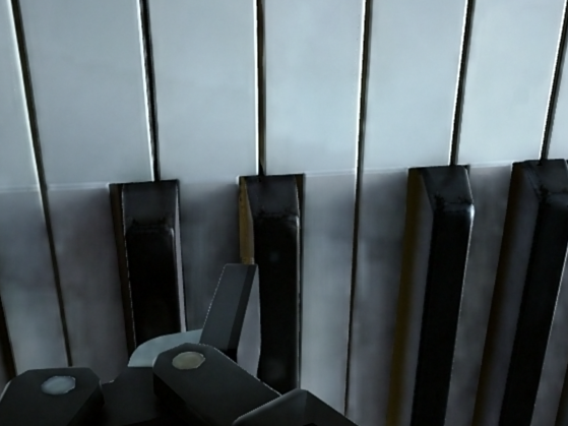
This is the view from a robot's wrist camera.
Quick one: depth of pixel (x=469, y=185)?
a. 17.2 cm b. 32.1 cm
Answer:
a
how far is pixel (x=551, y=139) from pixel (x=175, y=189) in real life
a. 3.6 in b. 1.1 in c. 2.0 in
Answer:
a
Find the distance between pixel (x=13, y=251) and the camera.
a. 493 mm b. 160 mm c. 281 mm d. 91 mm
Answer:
b
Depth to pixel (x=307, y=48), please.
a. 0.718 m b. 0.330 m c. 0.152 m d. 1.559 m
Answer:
c
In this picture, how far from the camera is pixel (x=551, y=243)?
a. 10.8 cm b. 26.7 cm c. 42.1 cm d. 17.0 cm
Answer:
d
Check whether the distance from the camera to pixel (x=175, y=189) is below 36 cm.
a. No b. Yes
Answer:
b
